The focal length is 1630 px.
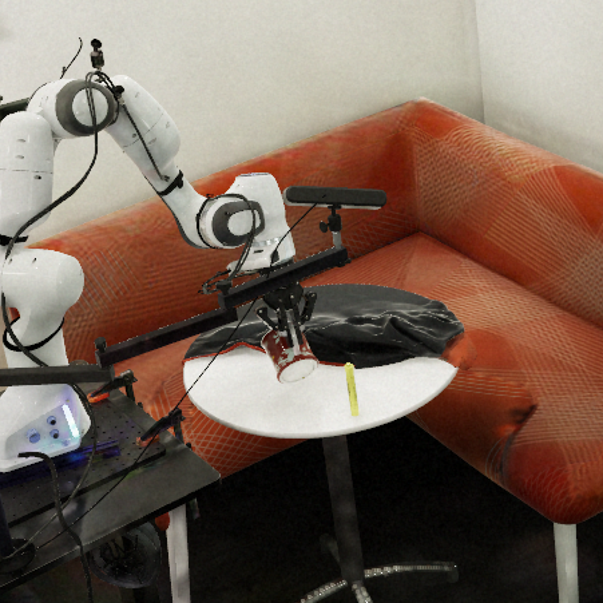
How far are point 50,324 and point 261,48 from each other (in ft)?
4.878

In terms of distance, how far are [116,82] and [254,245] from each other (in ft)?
1.423

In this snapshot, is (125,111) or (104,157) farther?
(104,157)

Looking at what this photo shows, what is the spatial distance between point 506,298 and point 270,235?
43.47 inches

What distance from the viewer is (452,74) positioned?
15.085 feet

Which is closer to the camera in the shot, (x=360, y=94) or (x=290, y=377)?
(x=290, y=377)

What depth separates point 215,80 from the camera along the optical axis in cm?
419.8

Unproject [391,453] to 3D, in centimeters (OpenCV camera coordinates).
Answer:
(24.1, 41.0, 438.5)

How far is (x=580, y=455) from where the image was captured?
11.652 feet

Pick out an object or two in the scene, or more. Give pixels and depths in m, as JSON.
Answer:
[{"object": "mug", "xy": [304, 363], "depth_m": 3.309}]

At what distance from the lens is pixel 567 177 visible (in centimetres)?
397.5

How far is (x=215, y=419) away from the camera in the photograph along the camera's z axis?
3347 millimetres

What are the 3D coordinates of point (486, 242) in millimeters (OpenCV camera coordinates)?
(484, -154, 4270)

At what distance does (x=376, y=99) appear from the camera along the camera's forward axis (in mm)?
4489

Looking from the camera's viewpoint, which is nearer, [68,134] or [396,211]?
[68,134]

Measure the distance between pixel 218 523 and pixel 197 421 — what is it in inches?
18.42

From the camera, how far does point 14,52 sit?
3.877m

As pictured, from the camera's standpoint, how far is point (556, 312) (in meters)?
4.045
